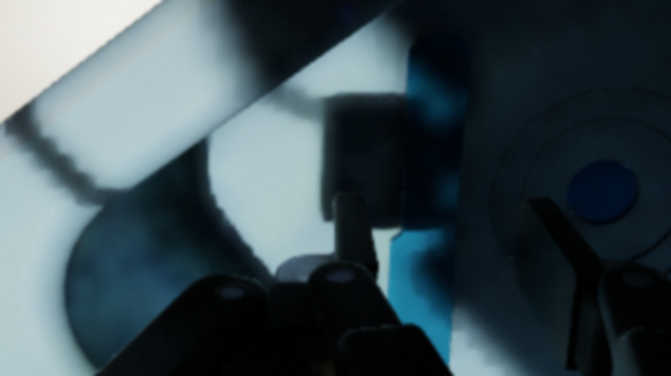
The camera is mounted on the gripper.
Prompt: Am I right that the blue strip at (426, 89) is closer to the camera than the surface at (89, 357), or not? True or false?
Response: False.

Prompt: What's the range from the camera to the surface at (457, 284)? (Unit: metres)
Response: 0.202

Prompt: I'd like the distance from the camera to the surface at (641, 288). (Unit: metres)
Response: 0.126

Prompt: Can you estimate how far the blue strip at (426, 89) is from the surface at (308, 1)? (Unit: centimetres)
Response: 7.1

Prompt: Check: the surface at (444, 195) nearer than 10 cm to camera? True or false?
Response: False.

